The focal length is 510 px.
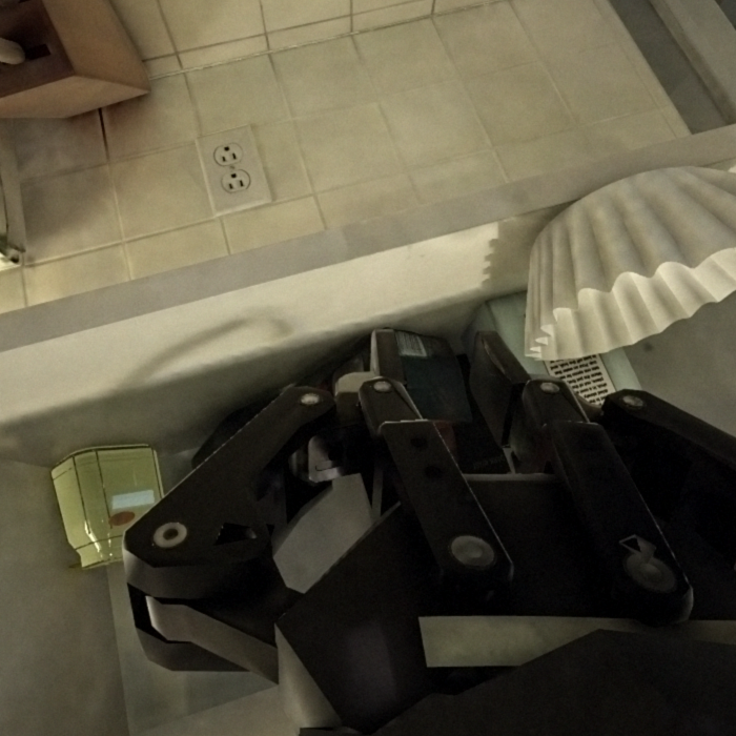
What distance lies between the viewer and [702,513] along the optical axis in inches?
4.47

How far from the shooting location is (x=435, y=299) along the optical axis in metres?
0.318

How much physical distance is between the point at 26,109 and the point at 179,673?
51.8 centimetres

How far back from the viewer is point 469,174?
59.7 cm

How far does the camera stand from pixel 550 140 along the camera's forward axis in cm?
61.4

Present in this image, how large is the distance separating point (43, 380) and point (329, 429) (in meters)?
0.209

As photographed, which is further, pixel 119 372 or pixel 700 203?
pixel 119 372

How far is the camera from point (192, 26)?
58.6 centimetres

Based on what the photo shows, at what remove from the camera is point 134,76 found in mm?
539

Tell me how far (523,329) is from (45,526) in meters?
0.376

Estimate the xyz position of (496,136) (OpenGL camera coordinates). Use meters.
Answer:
(0.155, 0.279, -0.614)

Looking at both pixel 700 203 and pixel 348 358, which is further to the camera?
pixel 348 358

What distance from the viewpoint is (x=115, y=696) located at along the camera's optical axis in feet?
1.342

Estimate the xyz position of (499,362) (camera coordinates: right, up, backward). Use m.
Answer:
(0.038, 0.002, -0.150)

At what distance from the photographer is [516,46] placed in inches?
25.93

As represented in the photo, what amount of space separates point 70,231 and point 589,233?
1.807 feet

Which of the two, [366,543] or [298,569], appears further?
[298,569]
